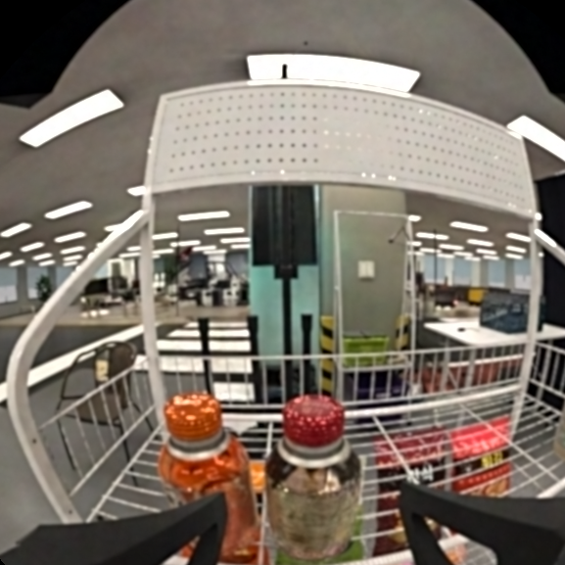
Query: Which is closer: the white wire rack @ [190, 180], the red capped clear bottle @ [306, 502]?
Result: The red capped clear bottle.
Query: What's the depth to the chair @ [106, 371]?
Result: About 1.5 meters.
Query: I'd like to know how much farther pixel [349, 306] is than the red bottle cap @ [325, 425] from where the camera is.
Result: About 1.8 meters.
Query: i need the depth for pixel [283, 244]
Result: About 1.2 meters.
